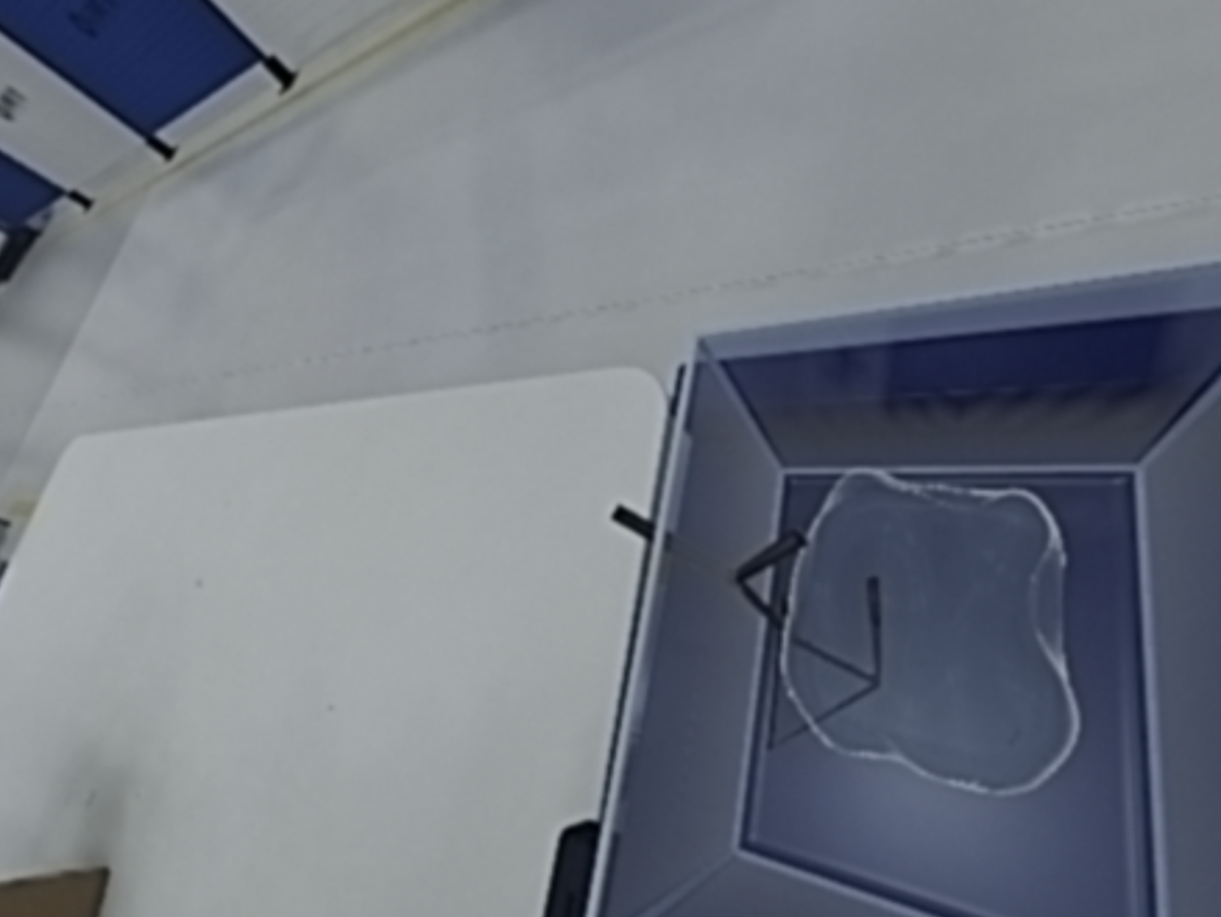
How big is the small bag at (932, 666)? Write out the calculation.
Physical span ≈ 4.8 cm
Endpoints: (917, 771), (958, 488)
Span in pixels = √((958 − 917)² + (771 − 488)²) = 286 px
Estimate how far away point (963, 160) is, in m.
1.06
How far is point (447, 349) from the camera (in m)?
1.64
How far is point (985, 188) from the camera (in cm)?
102.0
